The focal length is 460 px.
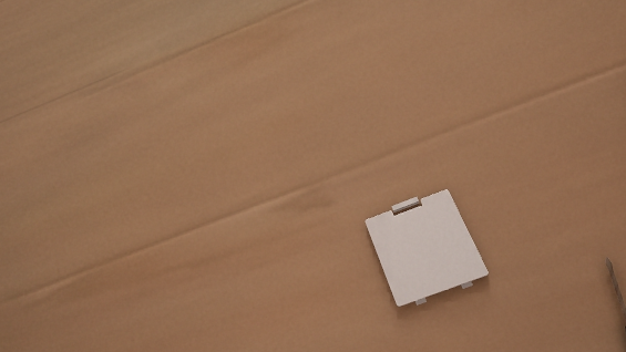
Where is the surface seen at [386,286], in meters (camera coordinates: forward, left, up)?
(0.291, -0.047, -0.070)

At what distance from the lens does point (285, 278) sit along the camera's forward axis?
0.309 metres

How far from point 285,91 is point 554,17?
208mm

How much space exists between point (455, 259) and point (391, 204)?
5.5 cm

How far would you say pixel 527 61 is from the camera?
1.077ft

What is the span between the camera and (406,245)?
0.295 m

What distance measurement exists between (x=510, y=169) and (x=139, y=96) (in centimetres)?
31.1

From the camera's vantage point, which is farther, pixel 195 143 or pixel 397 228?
pixel 195 143

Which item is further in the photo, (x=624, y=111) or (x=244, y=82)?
(x=244, y=82)

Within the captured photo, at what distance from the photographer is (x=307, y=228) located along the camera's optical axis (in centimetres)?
31.9

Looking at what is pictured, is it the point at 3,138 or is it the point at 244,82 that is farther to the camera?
the point at 3,138

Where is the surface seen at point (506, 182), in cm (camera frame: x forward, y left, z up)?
(29.8, -12.6, -0.4)

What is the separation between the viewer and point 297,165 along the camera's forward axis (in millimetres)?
341

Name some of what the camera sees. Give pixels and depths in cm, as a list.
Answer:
- white battery cover [439,239]: 29.2 cm

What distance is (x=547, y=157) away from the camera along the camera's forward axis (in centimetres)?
29.8

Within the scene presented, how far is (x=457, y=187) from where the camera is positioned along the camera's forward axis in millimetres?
305

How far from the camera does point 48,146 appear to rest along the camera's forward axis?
0.412 meters

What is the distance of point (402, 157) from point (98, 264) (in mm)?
243
